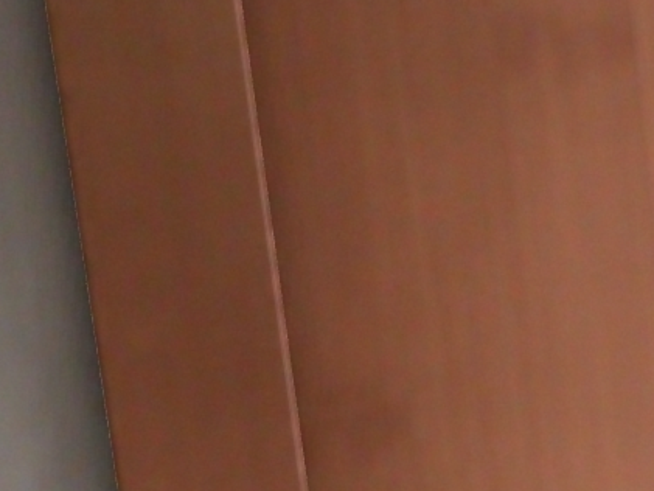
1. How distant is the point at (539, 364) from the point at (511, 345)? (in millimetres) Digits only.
3
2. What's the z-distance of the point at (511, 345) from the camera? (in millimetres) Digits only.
150
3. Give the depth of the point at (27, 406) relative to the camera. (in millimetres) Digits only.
163
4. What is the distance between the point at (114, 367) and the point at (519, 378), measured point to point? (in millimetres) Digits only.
38
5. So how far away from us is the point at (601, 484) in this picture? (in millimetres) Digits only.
152
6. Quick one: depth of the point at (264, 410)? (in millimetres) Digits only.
145
